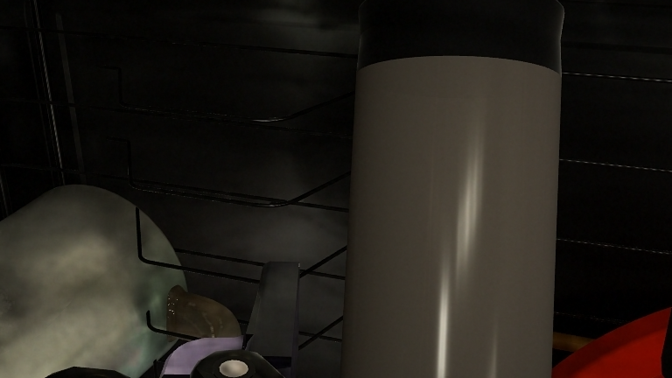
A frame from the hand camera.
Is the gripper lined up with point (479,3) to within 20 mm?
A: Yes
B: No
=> B
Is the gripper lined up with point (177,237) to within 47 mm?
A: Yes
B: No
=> B
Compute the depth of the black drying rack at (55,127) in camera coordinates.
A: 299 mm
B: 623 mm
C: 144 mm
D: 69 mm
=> A
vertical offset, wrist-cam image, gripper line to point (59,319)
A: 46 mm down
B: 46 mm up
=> A
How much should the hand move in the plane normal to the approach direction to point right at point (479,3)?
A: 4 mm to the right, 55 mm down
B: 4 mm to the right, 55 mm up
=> B
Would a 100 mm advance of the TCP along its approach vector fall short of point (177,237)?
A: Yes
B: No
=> A
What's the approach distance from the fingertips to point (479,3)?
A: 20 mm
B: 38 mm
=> B
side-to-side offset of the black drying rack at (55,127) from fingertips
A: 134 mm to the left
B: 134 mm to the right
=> A
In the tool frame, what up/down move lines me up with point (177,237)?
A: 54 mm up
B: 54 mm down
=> B
